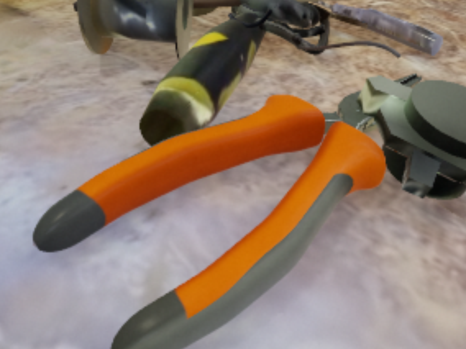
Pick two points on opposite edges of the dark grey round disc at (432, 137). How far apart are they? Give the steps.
True size ~ 4.5 cm
Edges: (428, 198), (437, 80)
Size in the image = sqrt((437 - 428)**2 + (198 - 80)**2) = 118 px
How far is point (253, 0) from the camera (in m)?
0.238
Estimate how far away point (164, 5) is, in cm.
19.9
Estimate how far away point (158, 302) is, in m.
0.097
